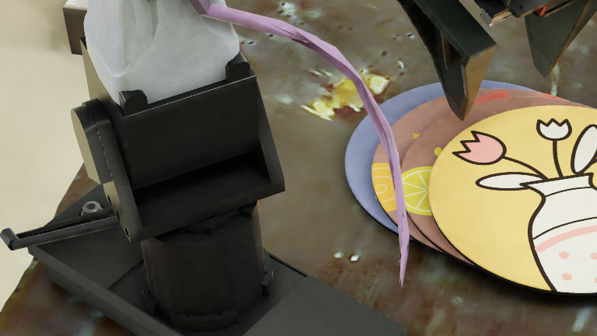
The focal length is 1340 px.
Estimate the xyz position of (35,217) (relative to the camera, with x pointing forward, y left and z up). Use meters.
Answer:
(1.867, 0.366, -0.069)

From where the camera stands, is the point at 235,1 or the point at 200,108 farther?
the point at 235,1

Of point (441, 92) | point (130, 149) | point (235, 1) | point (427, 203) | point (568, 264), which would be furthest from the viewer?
point (235, 1)

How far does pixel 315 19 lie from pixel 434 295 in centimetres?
27.6

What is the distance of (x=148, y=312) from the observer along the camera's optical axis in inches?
27.67

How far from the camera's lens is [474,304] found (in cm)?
73.4

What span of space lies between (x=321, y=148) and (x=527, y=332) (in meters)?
0.191

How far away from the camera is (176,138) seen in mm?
632

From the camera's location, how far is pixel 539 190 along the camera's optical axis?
779 mm

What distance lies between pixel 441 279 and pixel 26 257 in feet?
3.770

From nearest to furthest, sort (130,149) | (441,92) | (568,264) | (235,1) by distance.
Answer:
1. (130,149)
2. (568,264)
3. (441,92)
4. (235,1)

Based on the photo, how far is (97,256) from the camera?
735mm

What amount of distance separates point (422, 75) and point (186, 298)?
28.2 cm

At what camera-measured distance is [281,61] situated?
35.82 inches

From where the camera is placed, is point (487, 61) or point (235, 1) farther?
point (235, 1)

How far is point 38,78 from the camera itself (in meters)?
2.110

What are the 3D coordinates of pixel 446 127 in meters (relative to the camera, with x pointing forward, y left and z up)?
(0.832, -0.092, 0.025)

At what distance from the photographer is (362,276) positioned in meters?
0.754

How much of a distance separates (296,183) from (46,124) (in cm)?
126.6

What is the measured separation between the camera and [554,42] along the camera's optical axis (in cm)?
80.0

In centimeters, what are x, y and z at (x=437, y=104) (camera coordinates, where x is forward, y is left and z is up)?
(85.5, -8.8, 4.0)

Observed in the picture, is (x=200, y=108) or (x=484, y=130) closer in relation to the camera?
(x=200, y=108)

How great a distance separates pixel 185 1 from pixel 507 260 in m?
0.257
